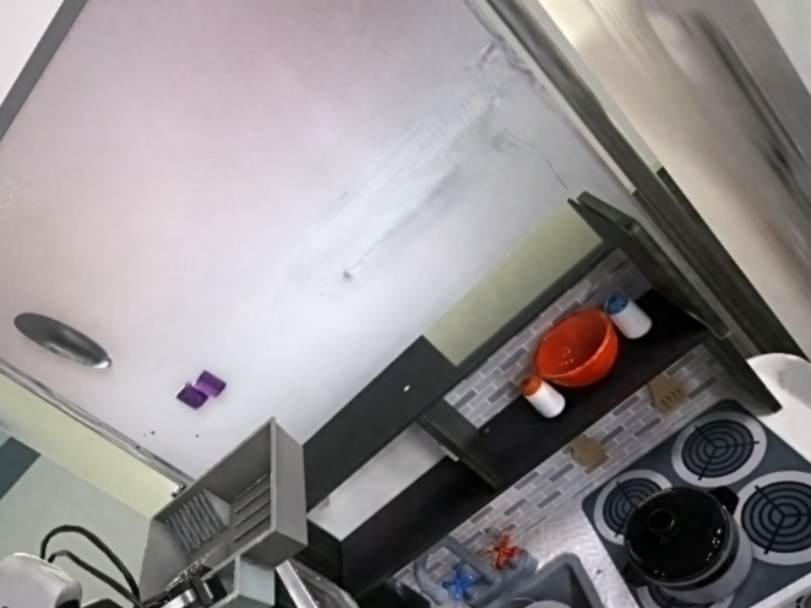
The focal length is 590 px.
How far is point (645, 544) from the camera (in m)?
0.70
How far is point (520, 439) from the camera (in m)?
0.78
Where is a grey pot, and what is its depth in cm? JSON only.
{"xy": [731, 577], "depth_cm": 65.4}
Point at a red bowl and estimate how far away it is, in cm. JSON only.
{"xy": [575, 349], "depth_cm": 78.0}
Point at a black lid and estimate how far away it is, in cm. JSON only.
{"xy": [663, 543], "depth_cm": 68.3}
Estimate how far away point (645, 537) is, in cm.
70.5
